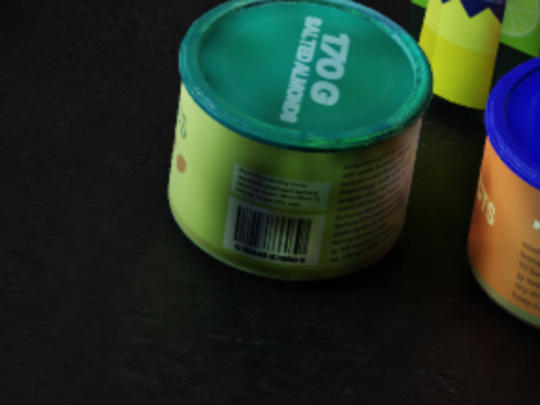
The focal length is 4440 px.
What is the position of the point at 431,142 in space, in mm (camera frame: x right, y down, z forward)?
(58, -22, 1608)

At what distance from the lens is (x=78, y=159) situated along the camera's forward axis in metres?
1.577

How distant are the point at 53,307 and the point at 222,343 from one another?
0.194 feet

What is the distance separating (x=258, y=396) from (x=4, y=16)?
0.727ft

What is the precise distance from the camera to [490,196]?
152.4 centimetres

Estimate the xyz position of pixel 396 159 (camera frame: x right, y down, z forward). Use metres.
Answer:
(0.043, -0.015, 1.521)

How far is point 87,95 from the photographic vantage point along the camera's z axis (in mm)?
1606

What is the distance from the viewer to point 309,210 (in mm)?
1515

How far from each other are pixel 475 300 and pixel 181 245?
0.104 meters

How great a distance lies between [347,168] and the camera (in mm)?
1507

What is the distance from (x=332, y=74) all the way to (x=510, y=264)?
0.090m

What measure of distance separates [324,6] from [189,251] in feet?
0.324

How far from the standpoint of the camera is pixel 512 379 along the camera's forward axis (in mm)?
1510

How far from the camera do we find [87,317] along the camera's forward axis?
151.0cm

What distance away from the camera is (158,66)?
1.625 m

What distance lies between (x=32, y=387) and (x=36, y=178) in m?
0.112

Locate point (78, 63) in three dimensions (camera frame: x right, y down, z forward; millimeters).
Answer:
(-70, -51, 1621)

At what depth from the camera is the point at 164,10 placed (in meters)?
1.652
